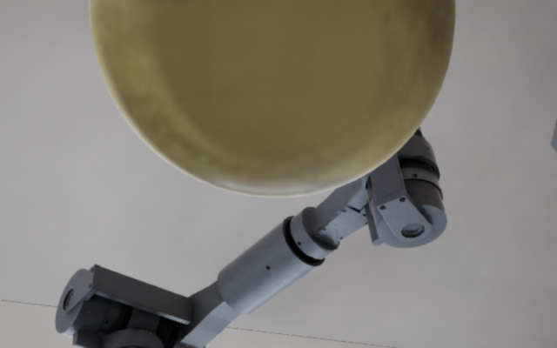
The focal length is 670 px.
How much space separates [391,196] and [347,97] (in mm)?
452

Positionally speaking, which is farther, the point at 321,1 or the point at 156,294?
the point at 156,294

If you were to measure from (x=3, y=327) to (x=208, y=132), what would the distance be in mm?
980

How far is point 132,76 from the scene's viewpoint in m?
0.103

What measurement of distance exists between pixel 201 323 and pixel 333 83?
0.687m

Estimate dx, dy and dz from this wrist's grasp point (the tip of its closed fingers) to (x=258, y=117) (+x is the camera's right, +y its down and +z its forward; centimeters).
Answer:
(-0.2, 1.2, 0.2)

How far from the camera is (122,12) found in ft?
0.324

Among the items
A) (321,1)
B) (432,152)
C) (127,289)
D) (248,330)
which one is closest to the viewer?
(321,1)

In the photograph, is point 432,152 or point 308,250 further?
point 308,250

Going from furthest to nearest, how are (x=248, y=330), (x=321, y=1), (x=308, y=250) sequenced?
(x=248, y=330) > (x=308, y=250) > (x=321, y=1)

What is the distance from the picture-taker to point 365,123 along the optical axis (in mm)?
107

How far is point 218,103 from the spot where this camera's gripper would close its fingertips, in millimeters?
13

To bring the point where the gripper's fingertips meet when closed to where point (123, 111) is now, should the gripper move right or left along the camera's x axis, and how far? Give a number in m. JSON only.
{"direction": "left", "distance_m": 0.024}

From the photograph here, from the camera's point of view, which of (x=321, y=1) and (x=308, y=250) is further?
(x=308, y=250)

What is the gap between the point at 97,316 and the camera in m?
0.721

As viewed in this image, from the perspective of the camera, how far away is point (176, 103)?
0.105 m

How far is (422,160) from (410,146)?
1.6cm

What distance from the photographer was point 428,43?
102 millimetres

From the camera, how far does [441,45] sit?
0.103 m

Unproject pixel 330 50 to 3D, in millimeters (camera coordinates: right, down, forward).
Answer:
(8, -19, 101)

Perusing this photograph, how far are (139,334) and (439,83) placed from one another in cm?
66.8

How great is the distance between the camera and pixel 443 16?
0.101m

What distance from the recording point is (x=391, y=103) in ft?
0.345

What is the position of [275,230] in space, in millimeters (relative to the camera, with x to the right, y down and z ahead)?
(-3, 58, 691)

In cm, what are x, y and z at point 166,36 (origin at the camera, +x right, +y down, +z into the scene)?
(-1.7, -2.0, 10.0)
